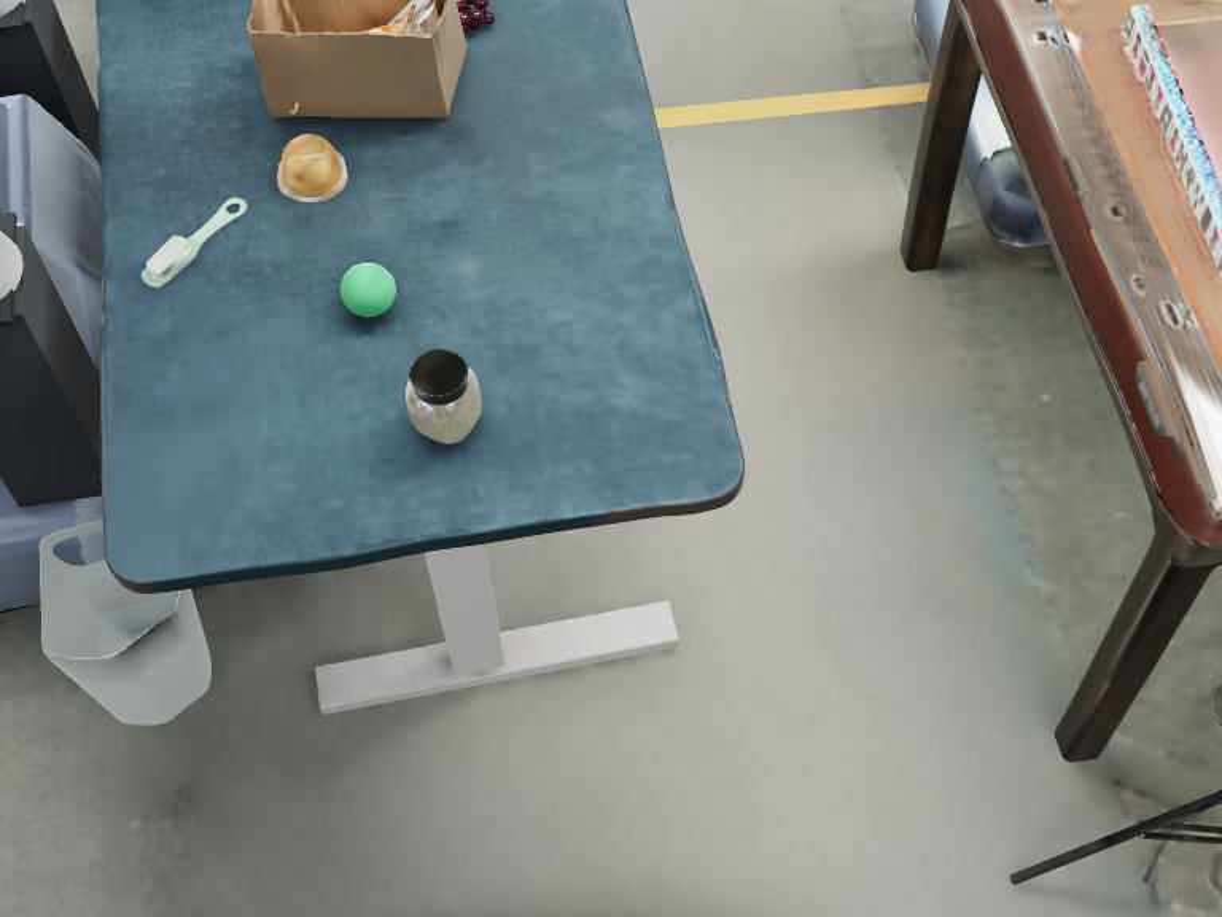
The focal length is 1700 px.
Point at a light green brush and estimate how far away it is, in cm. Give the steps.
Pixel: (174, 253)
Edges: (144, 282), (238, 197)
Size in the image = sqrt((238 - 144)**2 + (282 - 197)**2) = 127 px
Real size ~ 16.4 cm
Depth = focal length * real size / size in the image = 1700 * 16.4 / 127 = 219.5 cm
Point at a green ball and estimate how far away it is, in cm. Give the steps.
Pixel: (365, 288)
Edges: (340, 289), (396, 289)
Size in the image = 396 - 340 = 56 px
Real size ~ 6.5 cm
Depth = focal length * real size / size in the image = 1700 * 6.5 / 56 = 197.3 cm
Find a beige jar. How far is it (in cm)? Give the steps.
Pixel: (424, 416)
Edges: (410, 415), (480, 402)
Size in the image = sqrt((480 - 410)**2 + (415 - 402)**2) = 71 px
Real size ~ 8.0 cm
Depth = focal length * real size / size in the image = 1700 * 8.0 / 71 = 191.5 cm
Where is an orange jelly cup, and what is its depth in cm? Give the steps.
Pixel: (304, 182)
Edges: (311, 133), (311, 202)
Size in the image = 202 - 133 = 69 px
Real size ~ 8.5 cm
Depth = focal length * real size / size in the image = 1700 * 8.5 / 69 = 209.4 cm
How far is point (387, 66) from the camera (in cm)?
212.6
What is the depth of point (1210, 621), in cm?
263.5
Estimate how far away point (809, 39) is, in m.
3.292
